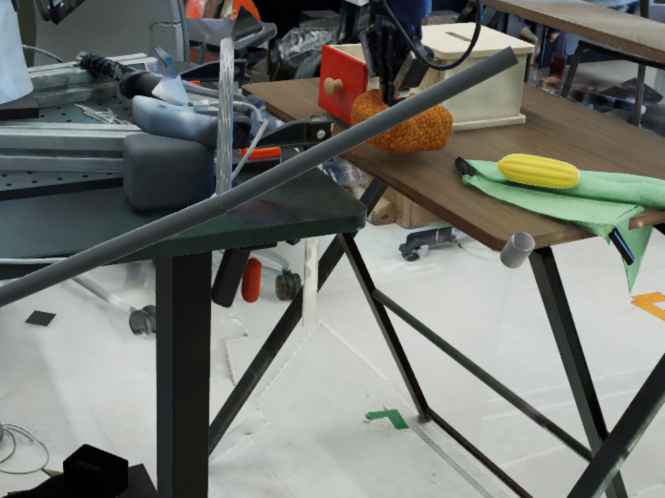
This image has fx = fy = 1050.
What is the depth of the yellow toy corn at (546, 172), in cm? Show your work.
True size ≈ 9.4 cm
Edges: (496, 165), (579, 177)
Size in the image = sqrt((579 - 496)^2 + (177 - 165)^2) = 84 px
Depth = focal length * true size / size in the image = 1050 * 9.4 / 84 = 117.5 cm
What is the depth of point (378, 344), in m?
2.29
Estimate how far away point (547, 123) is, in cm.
148.9
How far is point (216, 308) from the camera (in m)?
2.40
